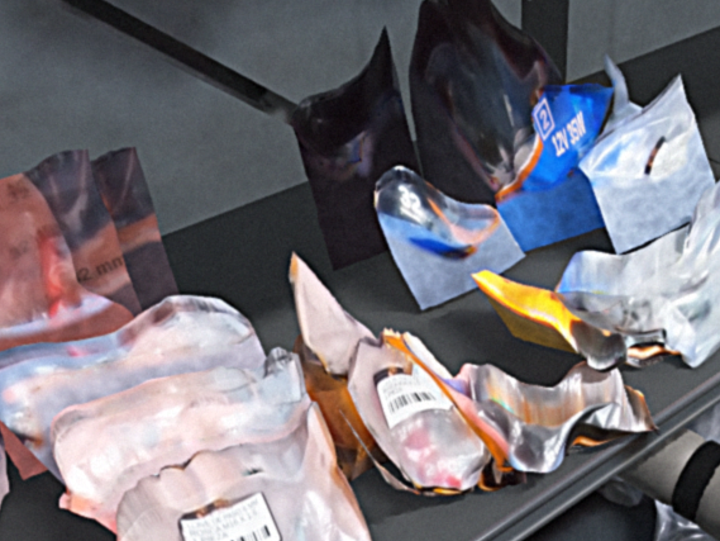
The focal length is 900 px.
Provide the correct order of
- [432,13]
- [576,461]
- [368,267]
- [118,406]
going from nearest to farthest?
[118,406]
[576,461]
[368,267]
[432,13]

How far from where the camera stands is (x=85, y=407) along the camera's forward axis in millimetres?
480

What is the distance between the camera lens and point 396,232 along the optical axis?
2.079 ft

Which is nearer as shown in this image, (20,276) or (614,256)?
(20,276)

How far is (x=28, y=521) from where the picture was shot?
525 mm

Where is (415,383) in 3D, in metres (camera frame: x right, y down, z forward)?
(0.032, 0.064, 0.509)

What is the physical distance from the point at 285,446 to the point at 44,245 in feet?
0.575

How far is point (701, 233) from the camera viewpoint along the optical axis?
1.904 ft

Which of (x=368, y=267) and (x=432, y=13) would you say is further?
(x=432, y=13)

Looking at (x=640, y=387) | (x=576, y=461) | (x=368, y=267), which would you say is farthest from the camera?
(x=368, y=267)

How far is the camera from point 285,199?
82.4 cm

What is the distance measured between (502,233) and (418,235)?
7.1 cm

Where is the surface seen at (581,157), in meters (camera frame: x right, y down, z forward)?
(0.162, -0.082, 0.655)

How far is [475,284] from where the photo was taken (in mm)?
662

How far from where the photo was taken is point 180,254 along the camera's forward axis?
76.1 cm

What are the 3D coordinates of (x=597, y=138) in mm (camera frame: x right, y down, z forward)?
(173, -96, 651)

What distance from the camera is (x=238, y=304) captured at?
689 mm

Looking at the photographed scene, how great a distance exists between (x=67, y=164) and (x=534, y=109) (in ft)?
1.054

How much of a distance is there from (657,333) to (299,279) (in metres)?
0.231

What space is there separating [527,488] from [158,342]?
220mm

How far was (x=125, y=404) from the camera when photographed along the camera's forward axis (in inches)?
18.75

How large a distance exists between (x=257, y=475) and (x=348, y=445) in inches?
2.84
